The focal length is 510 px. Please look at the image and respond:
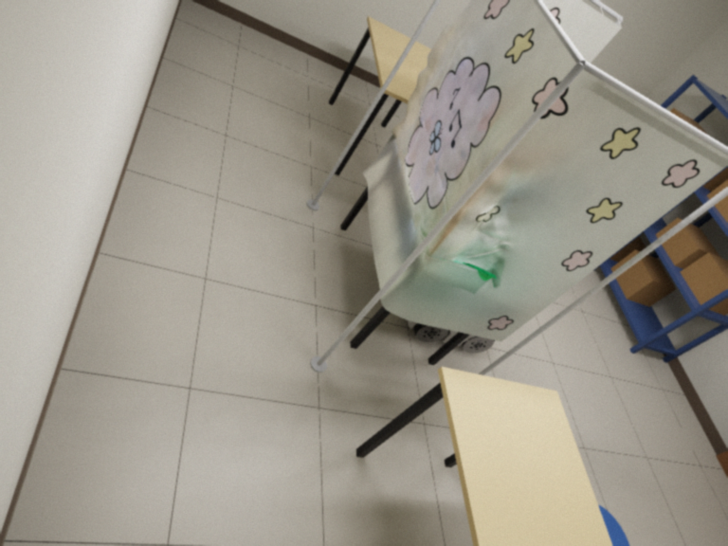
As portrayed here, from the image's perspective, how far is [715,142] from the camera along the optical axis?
5.499ft

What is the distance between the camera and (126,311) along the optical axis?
223.7cm

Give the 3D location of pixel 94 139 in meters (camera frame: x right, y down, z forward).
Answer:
(-0.569, -0.281, 1.081)

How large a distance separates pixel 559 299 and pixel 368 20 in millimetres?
2603

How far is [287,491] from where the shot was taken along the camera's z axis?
210.2 cm

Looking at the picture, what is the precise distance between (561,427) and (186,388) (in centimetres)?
154.1

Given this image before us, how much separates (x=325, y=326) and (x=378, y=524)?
0.997m

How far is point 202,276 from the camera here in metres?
2.548

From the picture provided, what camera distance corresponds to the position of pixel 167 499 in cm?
186.9

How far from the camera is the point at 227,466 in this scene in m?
2.043

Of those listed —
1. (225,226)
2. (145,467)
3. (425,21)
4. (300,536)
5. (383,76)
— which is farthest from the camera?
(383,76)

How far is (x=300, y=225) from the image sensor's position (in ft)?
10.290

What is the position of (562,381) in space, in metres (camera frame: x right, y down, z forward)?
(1.347, 0.736, 3.475)

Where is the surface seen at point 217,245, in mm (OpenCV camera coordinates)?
(-777, -148, 2719)

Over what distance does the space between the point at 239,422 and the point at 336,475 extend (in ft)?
1.604

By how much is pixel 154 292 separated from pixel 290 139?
1706 mm

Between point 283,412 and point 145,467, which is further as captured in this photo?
point 283,412

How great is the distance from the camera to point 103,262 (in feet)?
7.640

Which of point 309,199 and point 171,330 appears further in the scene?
point 309,199

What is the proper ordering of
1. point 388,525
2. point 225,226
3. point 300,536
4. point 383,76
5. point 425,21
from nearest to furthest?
point 300,536 → point 388,525 → point 425,21 → point 225,226 → point 383,76

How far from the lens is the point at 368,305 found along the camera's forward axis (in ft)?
7.246

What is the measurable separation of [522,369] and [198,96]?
2.806 m

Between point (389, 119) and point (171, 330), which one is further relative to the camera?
point (389, 119)
